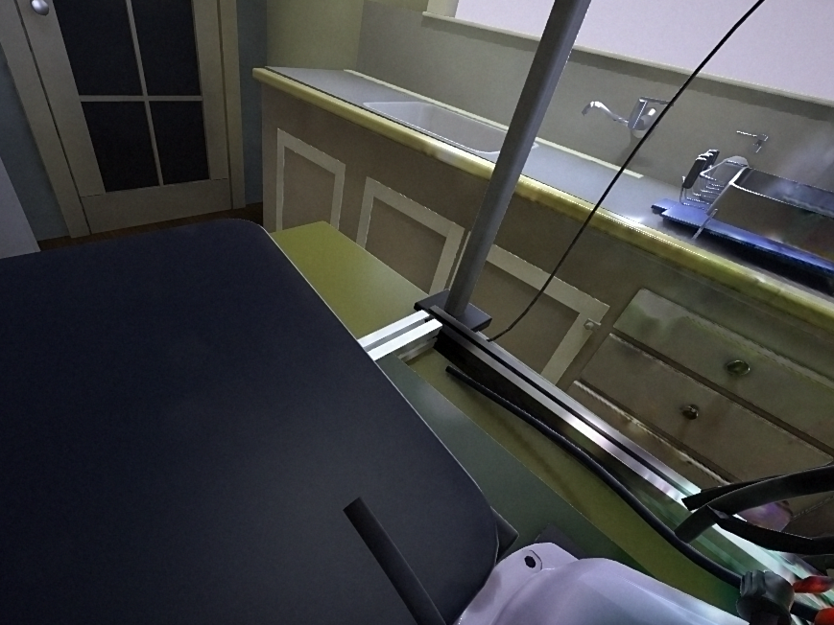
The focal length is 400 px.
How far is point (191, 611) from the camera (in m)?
0.153
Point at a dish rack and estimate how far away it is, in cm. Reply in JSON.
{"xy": [760, 205], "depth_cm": 75.5}
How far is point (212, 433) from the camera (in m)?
0.210
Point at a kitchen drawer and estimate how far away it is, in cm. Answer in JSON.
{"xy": [723, 347], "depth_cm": 82.3}
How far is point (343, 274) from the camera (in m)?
0.628
